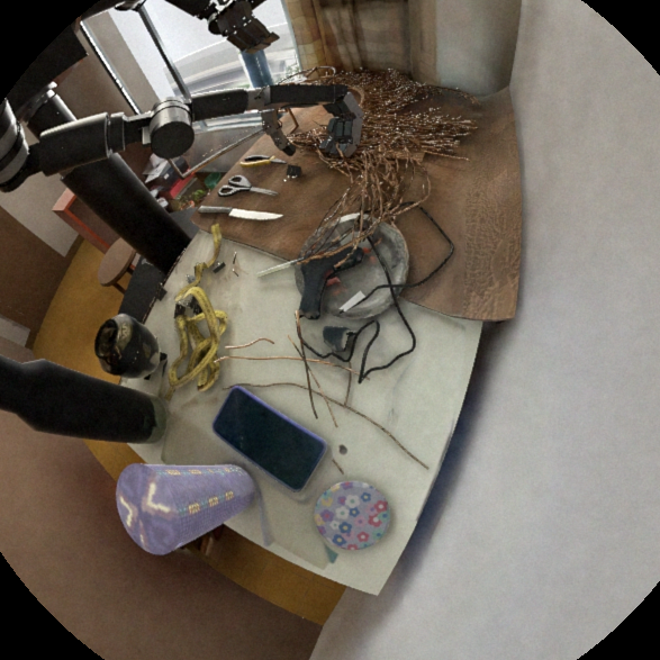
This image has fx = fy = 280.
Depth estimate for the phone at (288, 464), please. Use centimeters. 32.9 cm
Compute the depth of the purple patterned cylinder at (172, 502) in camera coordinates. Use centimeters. 17.7 cm
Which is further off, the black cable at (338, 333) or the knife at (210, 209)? the knife
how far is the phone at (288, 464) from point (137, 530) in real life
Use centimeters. 20.3 cm
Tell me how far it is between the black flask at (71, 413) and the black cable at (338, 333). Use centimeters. 36.0 cm
